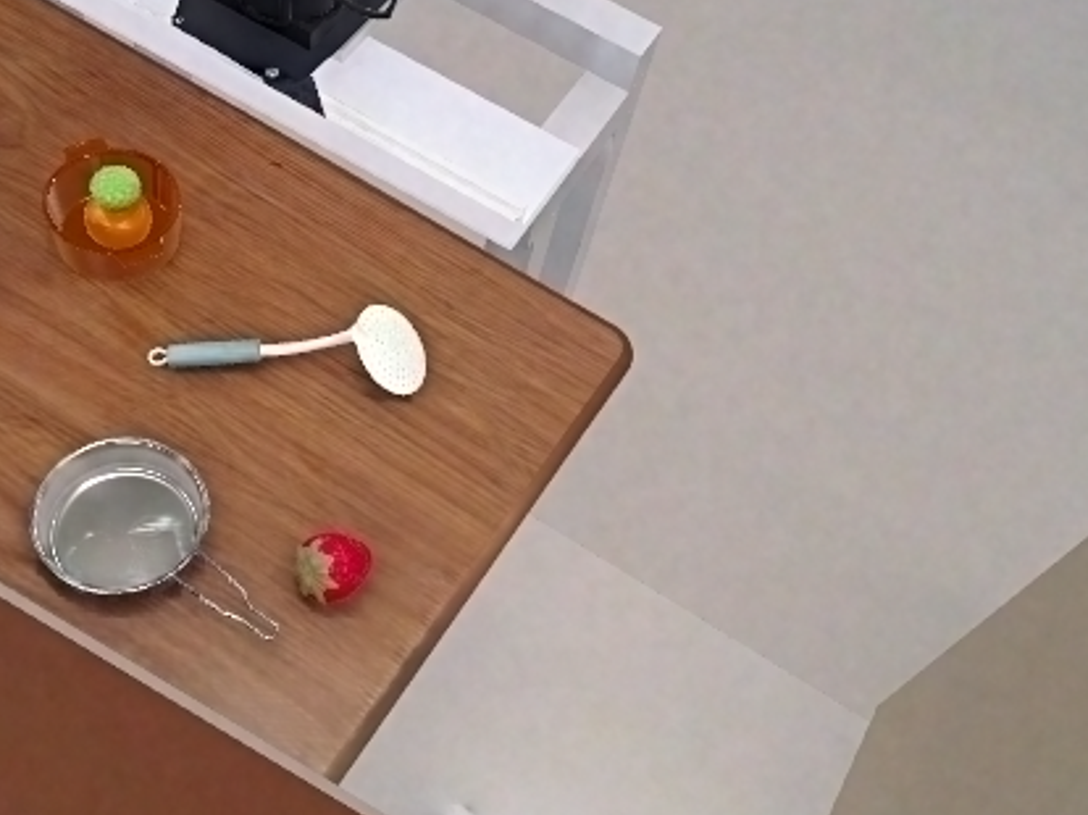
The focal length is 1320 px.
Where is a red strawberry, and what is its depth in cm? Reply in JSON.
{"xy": [340, 556], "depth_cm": 73.2}
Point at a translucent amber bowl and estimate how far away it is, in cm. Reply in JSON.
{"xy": [77, 253], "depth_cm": 82.1}
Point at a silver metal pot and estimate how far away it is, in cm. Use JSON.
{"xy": [82, 532], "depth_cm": 75.8}
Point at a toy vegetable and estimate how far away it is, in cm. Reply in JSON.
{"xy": [114, 227], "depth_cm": 84.3}
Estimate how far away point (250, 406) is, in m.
0.82
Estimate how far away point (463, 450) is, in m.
0.82
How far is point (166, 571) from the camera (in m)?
0.73
